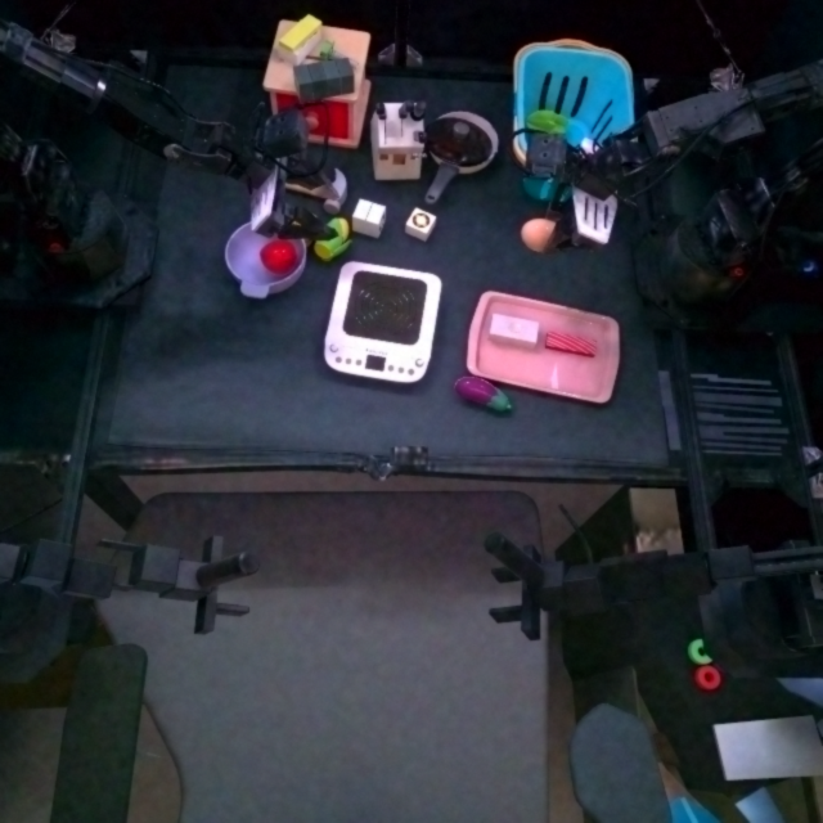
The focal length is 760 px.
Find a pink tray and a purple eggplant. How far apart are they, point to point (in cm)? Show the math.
Pink tray: pixel (490, 363), depth ≈ 114.2 cm
Purple eggplant: pixel (477, 390), depth ≈ 109.1 cm
Gap in the image plane ≈ 4.8 cm
Depth gap = 114.2 - 109.1 = 5.1 cm
Straight-line distance = sqrt(gap in the image plane^2 + depth gap^2) = sqrt(4.8^2 + 5.1^2) = 7.0 cm
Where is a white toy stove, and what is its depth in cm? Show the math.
Position in the image: (374, 297)
Opposite edges: (330, 315), (434, 331)
Apparent size = sqrt((434 - 330)^2 + (331 - 315)^2) = 105 px
Physical size ≈ 15.5 cm
Depth = focal length * physical size / apparent size = 760 * 15.5 / 105 = 112.2 cm
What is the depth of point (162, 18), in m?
1.28
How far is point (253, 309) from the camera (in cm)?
115.4
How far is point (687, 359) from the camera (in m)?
1.15
